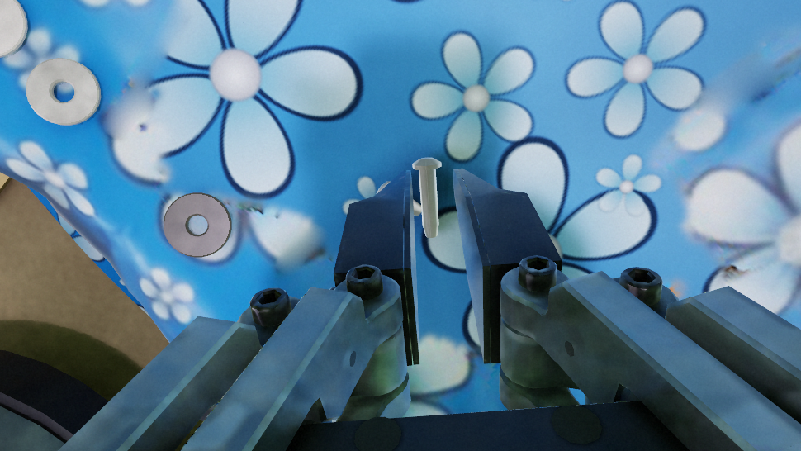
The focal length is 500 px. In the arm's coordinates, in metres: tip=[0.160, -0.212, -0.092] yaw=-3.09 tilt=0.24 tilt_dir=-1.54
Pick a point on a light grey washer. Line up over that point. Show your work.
Light grey washer: at (37, 88)
Where the gripper would land: (431, 175)
Offset right in the picture ≈ -0.104 m
Offset up in the picture ≈ 0.032 m
Picture right, in the arm's axes = (cos(yaw), sin(yaw)) = (cos(-3.09), sin(-3.09)) = (-0.999, -0.052)
Picture up, in the arm's axes = (-sin(yaw), cos(yaw)) = (0.052, -0.999)
Move = offset right × picture right + offset up × picture up = -0.104 × (-0.999, -0.052) + 0.032 × (0.052, -0.999) = (0.106, -0.027) m
Goal = tip + move = (0.160, -0.212) + (0.106, -0.027) = (0.266, -0.239) m
Distance to move = √(0.106² + (-0.027)²) = 0.109 m
Lined up to begin with (within 0.02 m)? 0.109 ≥ 0.02, so no
